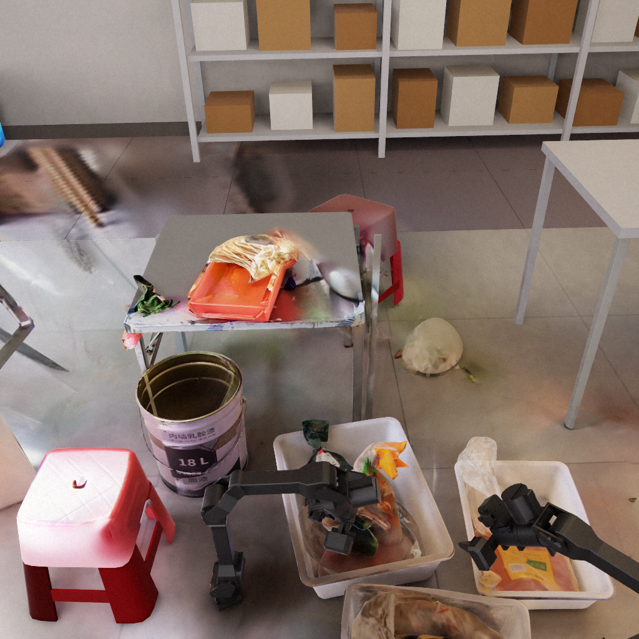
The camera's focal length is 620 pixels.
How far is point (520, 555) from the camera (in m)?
1.616
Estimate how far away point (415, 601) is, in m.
1.455
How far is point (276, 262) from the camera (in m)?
1.786
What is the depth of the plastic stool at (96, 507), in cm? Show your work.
Actual size ≈ 36.8 cm
Edge pixels: (96, 448), (96, 602)
Apparent size = 602 - 448 = 154 px
Distance from the camera = focal length · actual size / apparent size = 620 · 36.8 / 154 = 148.2 cm
